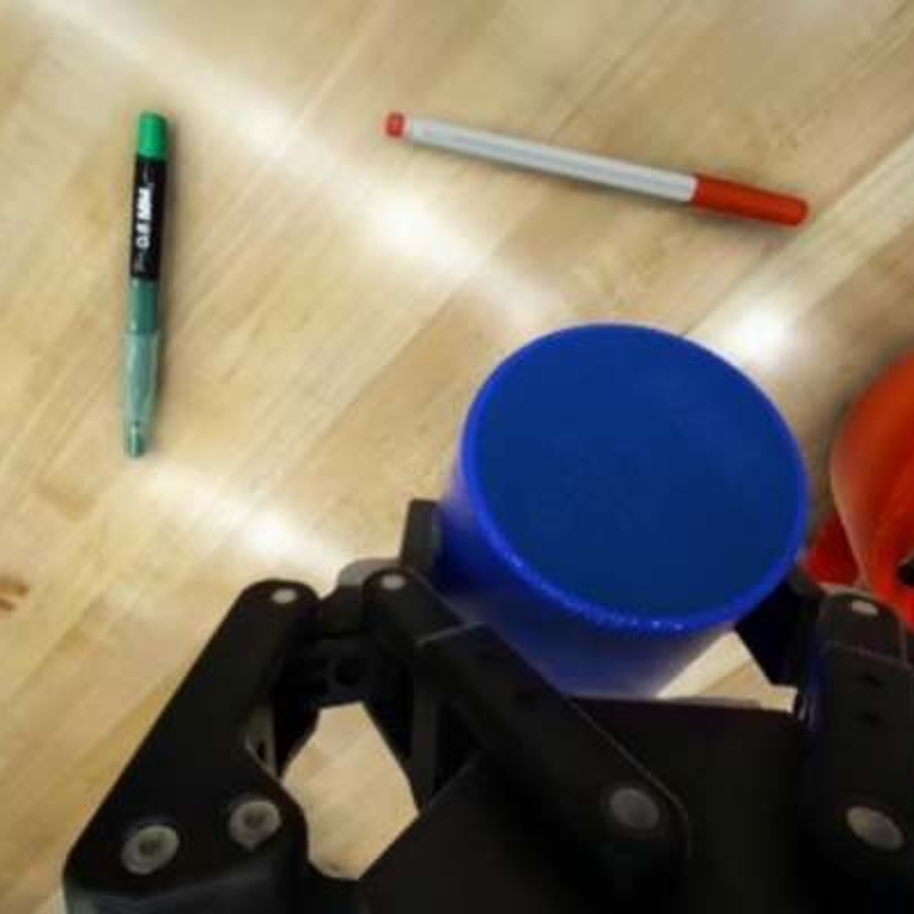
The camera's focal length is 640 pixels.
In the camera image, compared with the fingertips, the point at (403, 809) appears lower.
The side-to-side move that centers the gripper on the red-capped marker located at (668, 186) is 4.3 cm to the right.
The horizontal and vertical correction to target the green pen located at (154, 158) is 13.5 cm to the left and 9.5 cm up.
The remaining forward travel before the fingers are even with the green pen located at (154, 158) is 8.8 cm.
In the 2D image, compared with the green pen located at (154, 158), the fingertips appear lower.
